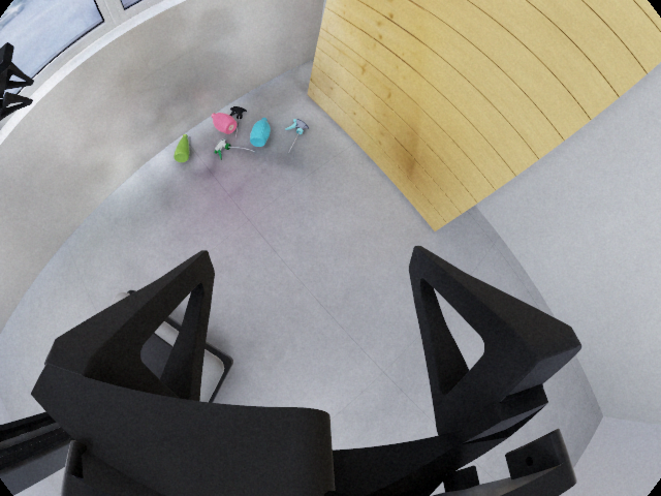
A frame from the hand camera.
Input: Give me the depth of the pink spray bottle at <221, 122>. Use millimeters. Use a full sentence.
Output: From where the picture was taken, the pink spray bottle at <221, 122> is about 1074mm away.
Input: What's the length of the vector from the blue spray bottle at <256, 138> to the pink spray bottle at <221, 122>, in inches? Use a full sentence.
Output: The actual distance between the blue spray bottle at <256, 138> and the pink spray bottle at <221, 122> is close to 7.5in.
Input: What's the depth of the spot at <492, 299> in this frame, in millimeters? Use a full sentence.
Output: From where the picture was taken, the spot at <492, 299> is about 68mm away.
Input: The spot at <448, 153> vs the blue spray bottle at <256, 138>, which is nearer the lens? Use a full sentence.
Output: The spot at <448, 153> and the blue spray bottle at <256, 138> differ in depth, and the closer of them is the spot at <448, 153>.
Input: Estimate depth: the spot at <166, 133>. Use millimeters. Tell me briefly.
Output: The spot at <166, 133> is at a depth of 1039mm.
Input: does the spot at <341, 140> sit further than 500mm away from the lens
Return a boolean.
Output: true
